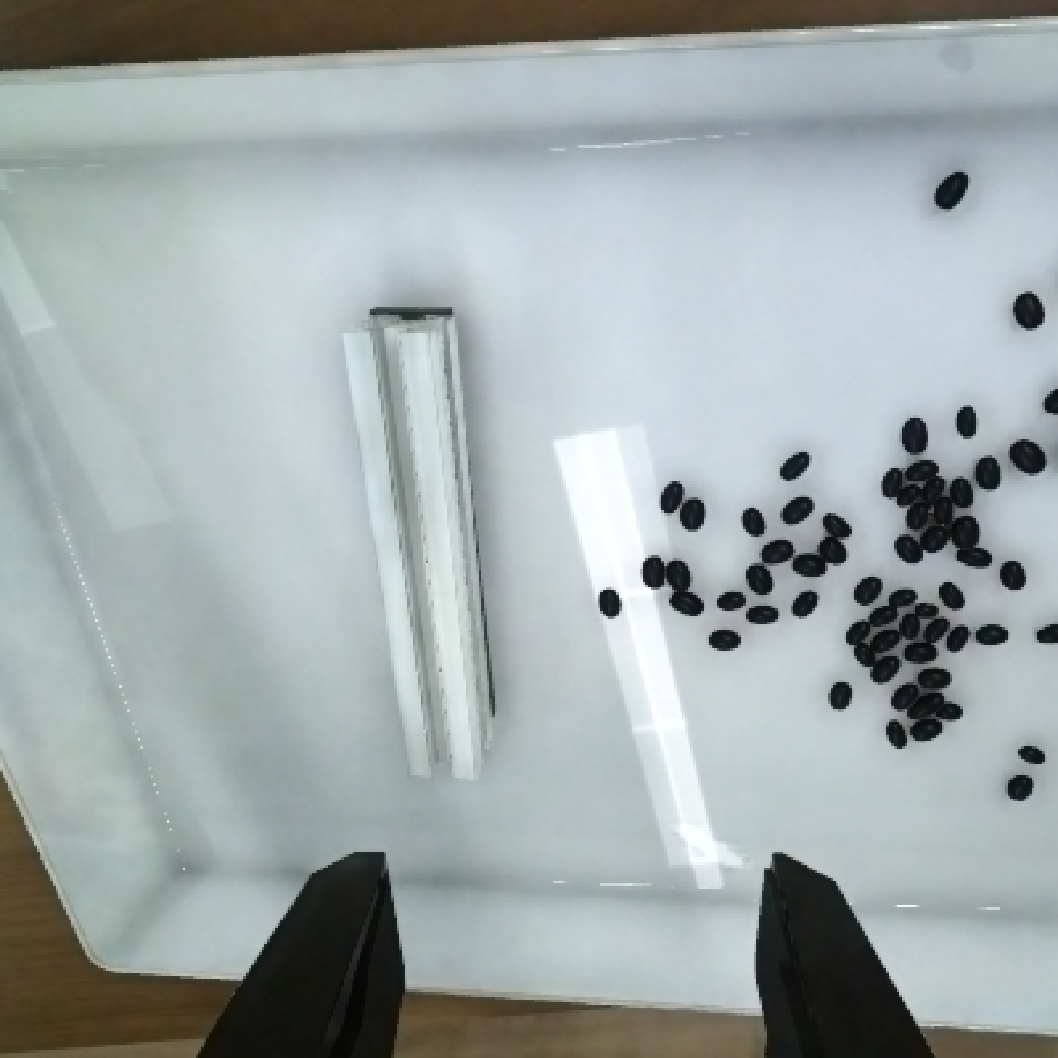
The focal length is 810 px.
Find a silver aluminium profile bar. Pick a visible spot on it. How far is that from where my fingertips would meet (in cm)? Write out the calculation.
Where the fingertips would meet: pixel (578, 925), depth ≈ 12.2 cm
Silver aluminium profile bar: pixel (416, 390), depth ≈ 17.6 cm
Forward = object depth − fingertip depth = 17.6 − 12.2 = 5.4 cm
Right of the fingertips ≈ -3.8 cm
Down from the fingertips ≈ -9.0 cm
Total distance = √(forward² + right² + down²) = √(5.4² + (-3.8)² + (-9.0)²) = 11.2 cm
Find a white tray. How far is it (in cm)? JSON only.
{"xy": [609, 260], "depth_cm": 18.5}
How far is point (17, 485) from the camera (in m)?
0.219
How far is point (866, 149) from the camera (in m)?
0.170
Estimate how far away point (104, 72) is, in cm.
14.8
